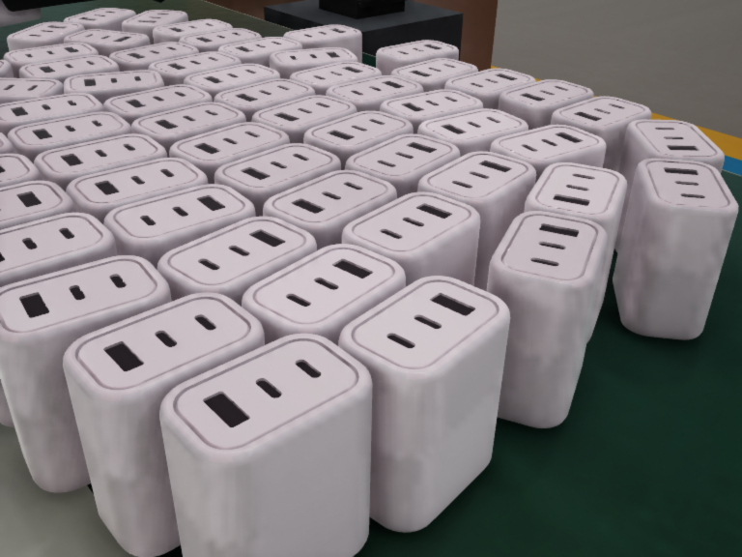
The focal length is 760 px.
<question>Okay, and how long is the white adapter @ (688, 254)?</question>
<answer>66 millimetres</answer>
<question>If I'm looking through this camera, how far away is the white adapter @ (688, 254)?</question>
<answer>254 millimetres</answer>
